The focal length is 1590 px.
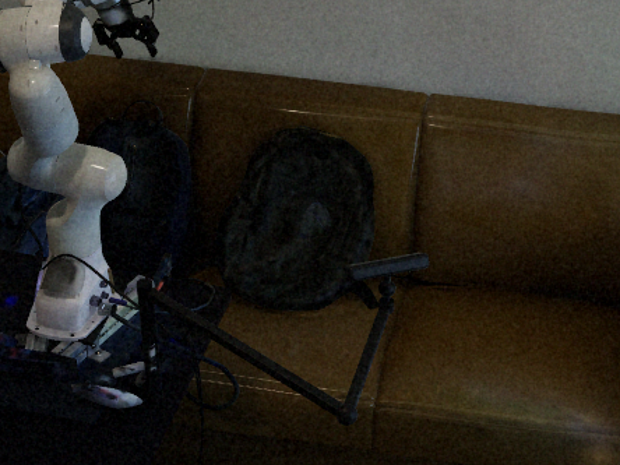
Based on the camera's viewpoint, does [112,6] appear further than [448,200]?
No

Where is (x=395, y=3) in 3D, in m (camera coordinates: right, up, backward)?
(0.213, 0.568, -3.925)

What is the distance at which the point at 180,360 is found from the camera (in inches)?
132.76

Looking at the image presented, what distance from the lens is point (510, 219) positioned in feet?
12.936

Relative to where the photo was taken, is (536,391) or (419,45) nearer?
(536,391)

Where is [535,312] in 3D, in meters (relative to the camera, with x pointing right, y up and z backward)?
(0.563, -0.199, -3.965)

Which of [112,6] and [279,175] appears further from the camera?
[279,175]

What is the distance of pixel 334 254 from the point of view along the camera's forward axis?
12.935 ft

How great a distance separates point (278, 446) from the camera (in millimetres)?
3856

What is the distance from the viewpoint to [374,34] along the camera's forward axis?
13.085ft

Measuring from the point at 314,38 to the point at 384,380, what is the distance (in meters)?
0.901

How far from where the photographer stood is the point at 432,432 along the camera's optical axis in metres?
3.710

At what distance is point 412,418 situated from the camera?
3.700m

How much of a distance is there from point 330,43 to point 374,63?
0.124 m

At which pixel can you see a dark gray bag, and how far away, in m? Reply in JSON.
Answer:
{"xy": [313, 176], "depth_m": 3.985}

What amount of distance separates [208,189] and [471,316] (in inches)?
29.58

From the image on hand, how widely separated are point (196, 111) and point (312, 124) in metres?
0.305

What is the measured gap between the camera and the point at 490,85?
4.007 m
